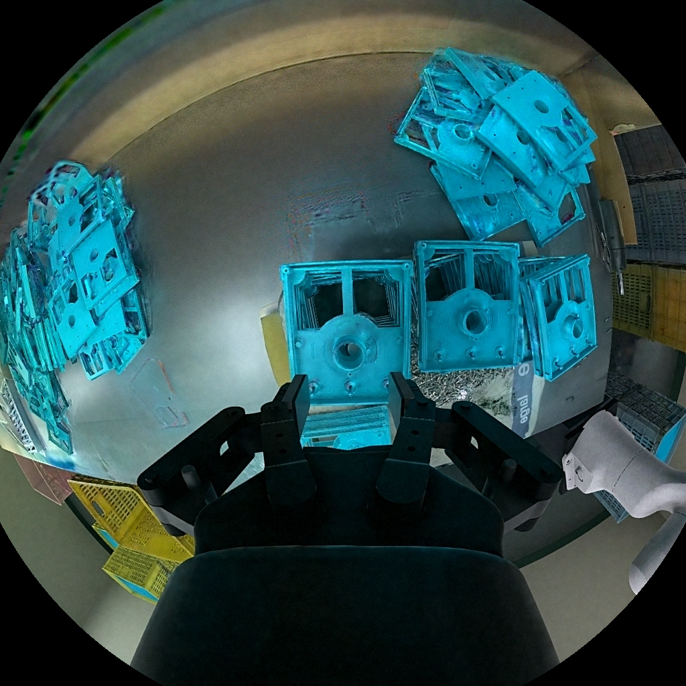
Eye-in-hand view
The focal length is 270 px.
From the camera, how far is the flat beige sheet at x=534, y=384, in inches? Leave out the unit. 13.3
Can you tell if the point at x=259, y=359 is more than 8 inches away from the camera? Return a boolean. True
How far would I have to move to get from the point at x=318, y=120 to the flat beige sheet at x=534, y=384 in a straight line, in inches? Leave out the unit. 19.4
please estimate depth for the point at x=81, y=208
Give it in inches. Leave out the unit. 9.1
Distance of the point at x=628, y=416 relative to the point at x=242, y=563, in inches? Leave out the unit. 61.2
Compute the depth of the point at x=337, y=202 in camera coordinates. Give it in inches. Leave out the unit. 11.7
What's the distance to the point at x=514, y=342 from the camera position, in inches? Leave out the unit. 8.3
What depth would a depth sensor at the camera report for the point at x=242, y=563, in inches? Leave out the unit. 0.9
